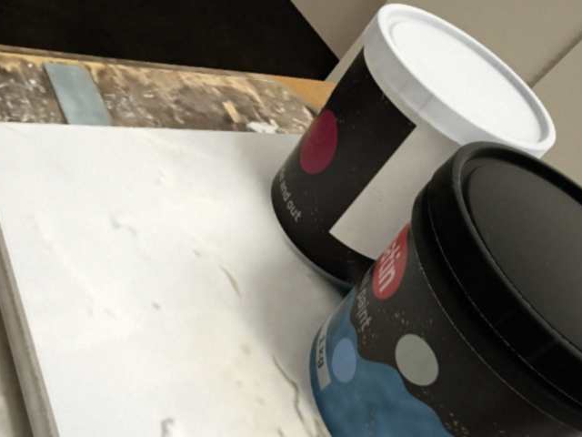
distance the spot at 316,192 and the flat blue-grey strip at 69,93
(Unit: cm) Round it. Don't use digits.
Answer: eighteen centimetres
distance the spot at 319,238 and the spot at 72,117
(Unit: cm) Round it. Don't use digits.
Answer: eighteen centimetres
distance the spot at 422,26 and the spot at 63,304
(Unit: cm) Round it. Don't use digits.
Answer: twenty-three centimetres
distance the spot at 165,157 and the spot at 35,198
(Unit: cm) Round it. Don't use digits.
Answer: eight centimetres
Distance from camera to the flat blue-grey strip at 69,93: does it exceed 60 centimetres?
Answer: no
